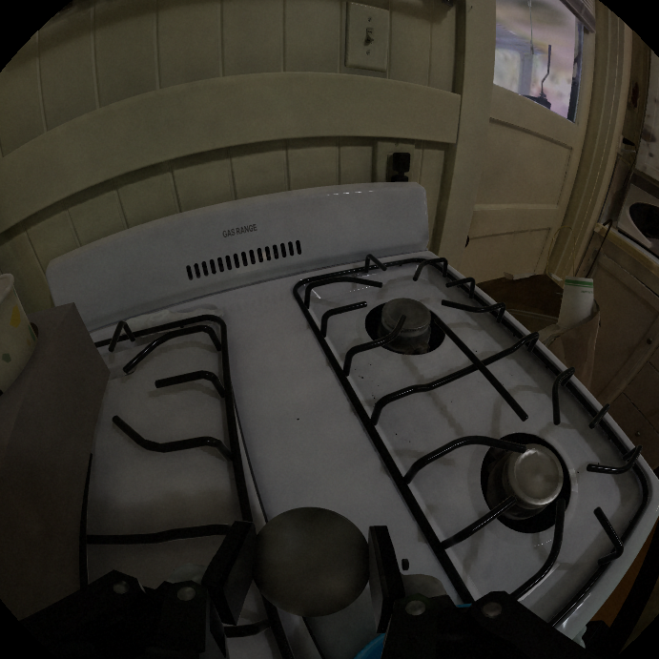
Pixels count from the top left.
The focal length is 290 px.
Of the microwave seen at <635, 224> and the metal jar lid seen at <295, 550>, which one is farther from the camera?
Probably the microwave.
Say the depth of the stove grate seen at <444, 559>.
About 14.1 centimeters.
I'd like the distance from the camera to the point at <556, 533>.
The point at <556, 533> sits about 11.9 centimeters away.
